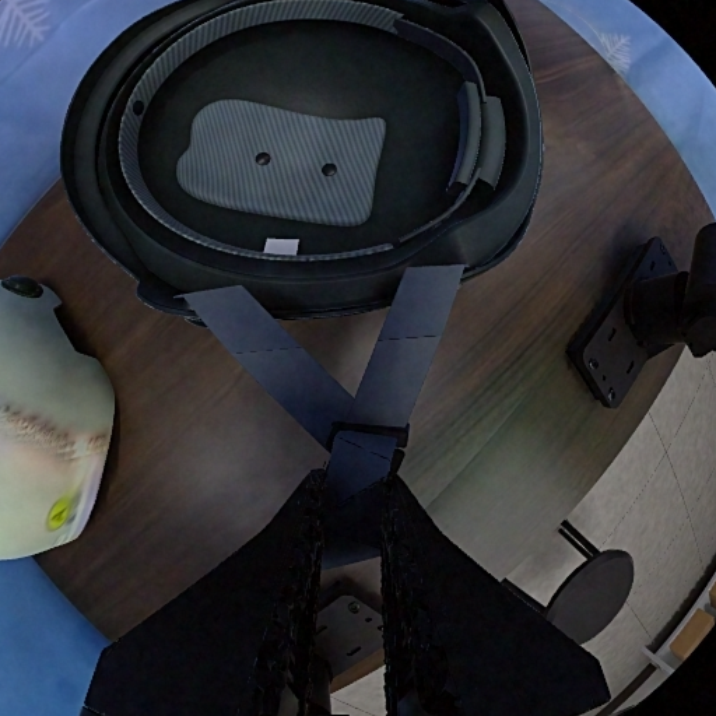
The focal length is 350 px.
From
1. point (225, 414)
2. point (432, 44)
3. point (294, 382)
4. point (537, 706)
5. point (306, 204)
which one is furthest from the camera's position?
point (225, 414)

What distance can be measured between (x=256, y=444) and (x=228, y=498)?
0.051 meters

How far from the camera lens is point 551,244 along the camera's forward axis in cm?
28.2

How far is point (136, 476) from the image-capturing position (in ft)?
0.774

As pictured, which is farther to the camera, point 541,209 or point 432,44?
point 541,209

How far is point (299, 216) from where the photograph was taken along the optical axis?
0.220m

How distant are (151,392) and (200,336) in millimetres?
60

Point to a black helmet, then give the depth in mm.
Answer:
(241, 148), 212 mm

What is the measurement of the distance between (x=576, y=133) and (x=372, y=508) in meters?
0.440

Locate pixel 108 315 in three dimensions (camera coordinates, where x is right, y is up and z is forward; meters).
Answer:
(-0.203, 0.036, 0.236)

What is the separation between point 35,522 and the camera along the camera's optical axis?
142 millimetres

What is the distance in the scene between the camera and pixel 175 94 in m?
0.167

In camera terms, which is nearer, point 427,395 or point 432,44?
point 432,44

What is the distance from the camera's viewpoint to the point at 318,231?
0.219m

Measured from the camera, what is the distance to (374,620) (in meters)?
0.226

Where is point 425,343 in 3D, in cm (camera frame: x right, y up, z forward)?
(2.1, 0.5, 10.8)

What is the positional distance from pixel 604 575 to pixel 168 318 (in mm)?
1015

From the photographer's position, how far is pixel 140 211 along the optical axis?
15.7cm
